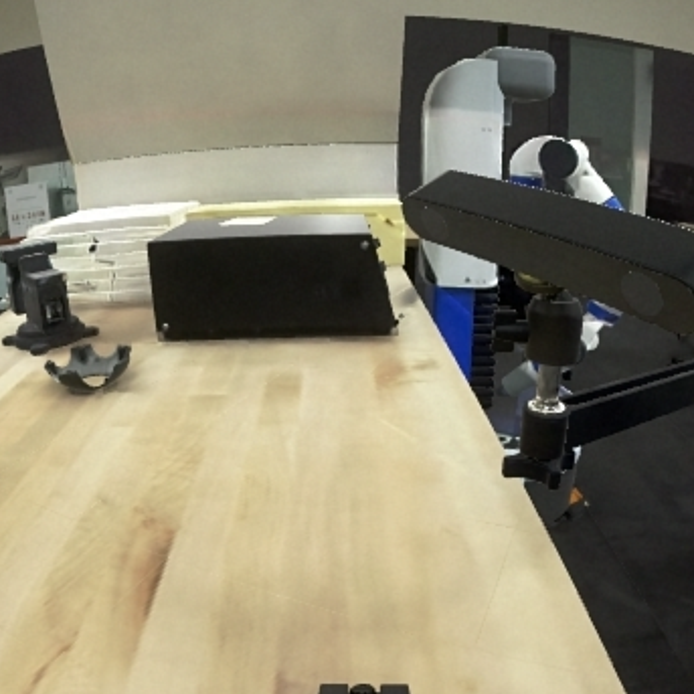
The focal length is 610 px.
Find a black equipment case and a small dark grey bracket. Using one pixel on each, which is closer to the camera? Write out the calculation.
Black equipment case: at (300, 288), depth: about 82.0 cm
Small dark grey bracket: at (83, 355), depth: about 73.4 cm
Comparison: 73.4 < 82.0
Closer: small dark grey bracket
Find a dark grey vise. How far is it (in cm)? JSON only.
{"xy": [45, 290], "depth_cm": 80.1}
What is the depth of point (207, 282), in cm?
80.9
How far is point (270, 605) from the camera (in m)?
0.366
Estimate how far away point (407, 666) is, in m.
0.320
